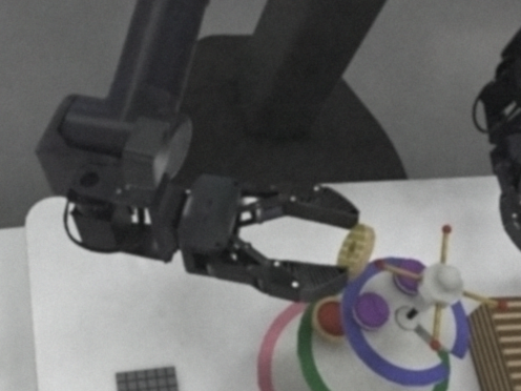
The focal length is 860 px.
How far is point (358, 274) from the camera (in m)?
0.793
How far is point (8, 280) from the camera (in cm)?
109.4
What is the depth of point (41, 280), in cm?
106.1
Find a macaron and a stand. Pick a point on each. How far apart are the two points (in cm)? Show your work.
Macaron: pixel (373, 310), depth ≈ 85.8 cm
Stand: pixel (446, 285), depth ≈ 80.2 cm
Gap across the image ≈ 7.1 cm
Depth gap = 85.8 - 80.2 = 5.6 cm
Straight-line distance = sqrt(gap across the image^2 + depth gap^2) = sqrt(7.1^2 + 5.6^2) = 9.0 cm
